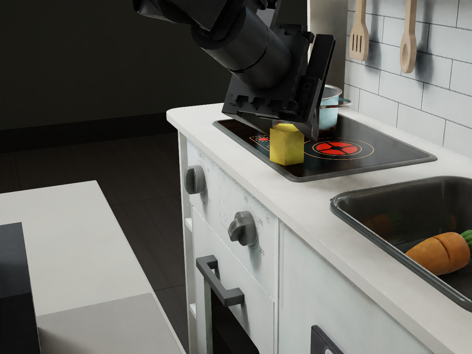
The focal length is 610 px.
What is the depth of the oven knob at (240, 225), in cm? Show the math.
True size ≈ 4.0 cm
Endpoints: (238, 211), (244, 245)
Size in the image = √((244 - 238)² + (245 - 211)²) = 35 px
Depth = focal length · true size / size in the image = 610 · 4.0 / 35 = 69.7 cm
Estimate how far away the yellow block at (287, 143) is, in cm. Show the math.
True size ≈ 5.2 cm
Endpoints: (287, 123), (287, 165)
Size in the image = 165 - 123 = 42 px
Depth = focal length · true size / size in the image = 610 · 5.2 / 42 = 75.5 cm
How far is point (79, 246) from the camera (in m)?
0.81
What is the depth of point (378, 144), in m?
0.78
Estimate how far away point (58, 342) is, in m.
0.60
